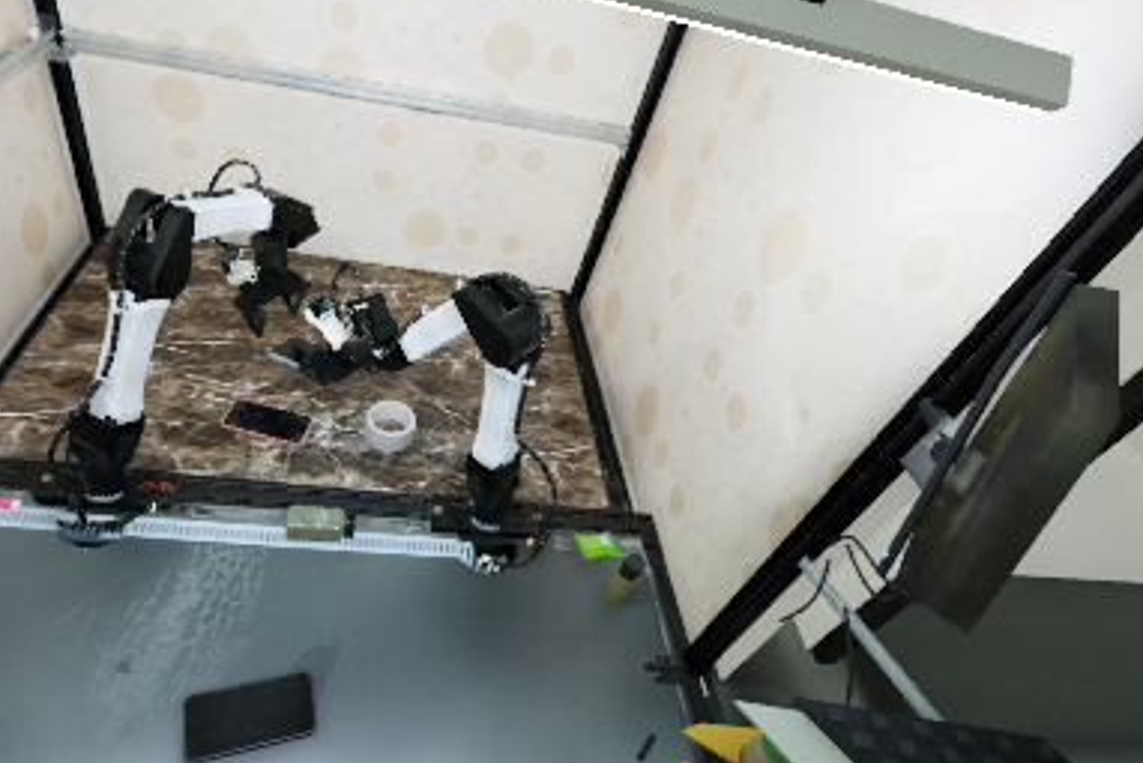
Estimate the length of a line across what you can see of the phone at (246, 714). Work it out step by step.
Real span ~ 8.2 cm
Endpoints: (240, 685), (255, 751)
Span in the image = sqrt((255 - 240)**2 + (751 - 685)**2) = 68 px
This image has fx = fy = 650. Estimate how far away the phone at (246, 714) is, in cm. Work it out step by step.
Depth = focal length * real span / span in the image = 650 * 8.2 / 68 = 78.4 cm
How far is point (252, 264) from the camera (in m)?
1.19
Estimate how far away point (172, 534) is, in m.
0.99
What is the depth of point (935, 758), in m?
0.61
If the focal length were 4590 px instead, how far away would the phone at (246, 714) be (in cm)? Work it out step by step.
Depth = focal length * real span / span in the image = 4590 * 8.2 / 68 = 553.5 cm
